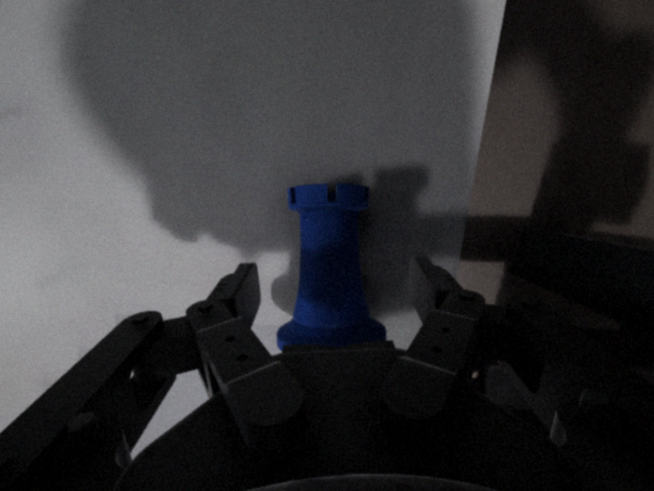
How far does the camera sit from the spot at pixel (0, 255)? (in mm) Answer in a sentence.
Along the camera's viewing axis, the spot at pixel (0, 255) is 195 mm out.

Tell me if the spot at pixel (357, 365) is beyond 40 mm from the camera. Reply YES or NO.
YES

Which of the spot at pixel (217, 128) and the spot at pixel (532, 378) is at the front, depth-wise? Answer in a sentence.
Between the spot at pixel (217, 128) and the spot at pixel (532, 378), the one closer to the camera is the spot at pixel (532, 378).

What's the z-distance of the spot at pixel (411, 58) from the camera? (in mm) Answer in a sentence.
Measured from the camera, the spot at pixel (411, 58) is 176 mm away.

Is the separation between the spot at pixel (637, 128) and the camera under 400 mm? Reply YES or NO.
NO

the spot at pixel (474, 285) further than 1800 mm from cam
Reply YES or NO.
NO

